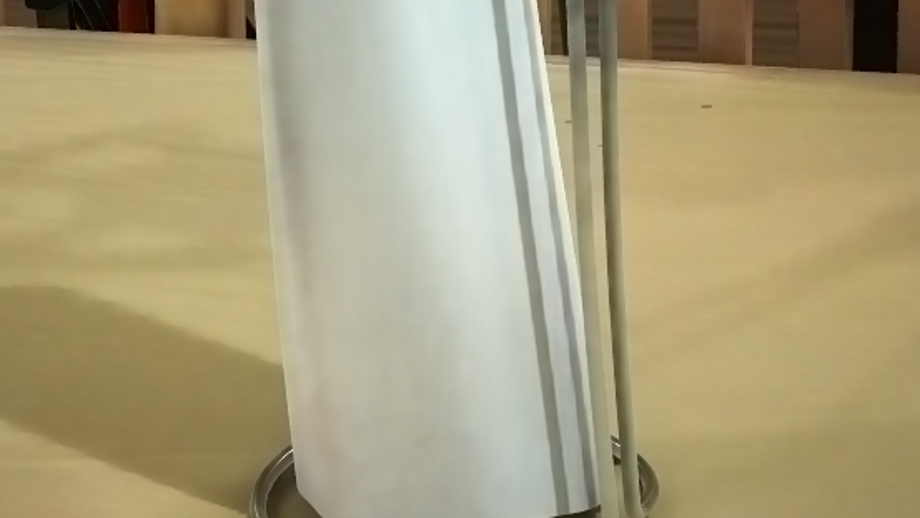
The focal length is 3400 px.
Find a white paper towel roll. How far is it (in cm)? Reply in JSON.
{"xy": [443, 24], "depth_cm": 99.1}
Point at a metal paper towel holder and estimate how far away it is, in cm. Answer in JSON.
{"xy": [598, 402], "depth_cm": 101.6}
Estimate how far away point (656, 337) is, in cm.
118.9
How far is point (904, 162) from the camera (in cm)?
133.7
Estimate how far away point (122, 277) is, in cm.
126.8
